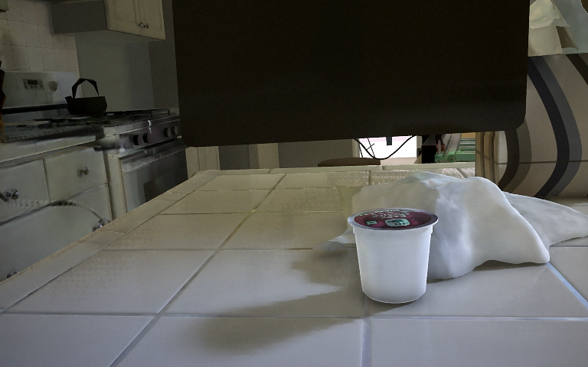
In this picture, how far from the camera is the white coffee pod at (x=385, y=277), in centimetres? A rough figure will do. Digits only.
28
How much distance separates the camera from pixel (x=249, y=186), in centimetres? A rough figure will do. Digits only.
64
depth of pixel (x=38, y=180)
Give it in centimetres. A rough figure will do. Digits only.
164
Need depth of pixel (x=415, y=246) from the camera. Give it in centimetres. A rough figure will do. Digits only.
27
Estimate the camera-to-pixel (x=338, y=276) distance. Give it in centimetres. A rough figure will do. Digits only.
33
